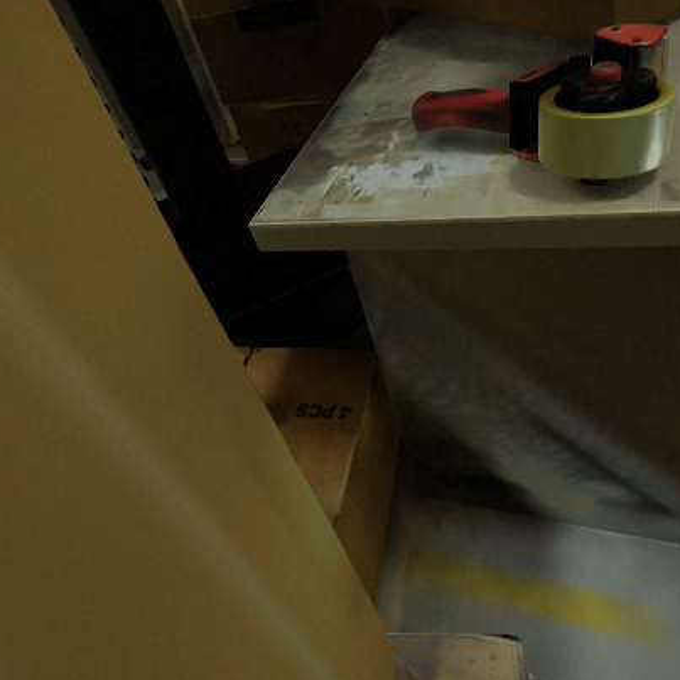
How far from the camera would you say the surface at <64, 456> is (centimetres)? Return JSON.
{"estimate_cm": 25.8}
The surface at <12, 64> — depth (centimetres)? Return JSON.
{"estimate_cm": 22.9}
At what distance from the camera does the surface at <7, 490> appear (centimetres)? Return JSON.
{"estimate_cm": 23.1}
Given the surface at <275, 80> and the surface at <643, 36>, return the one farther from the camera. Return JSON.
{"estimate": "surface at <275, 80>"}
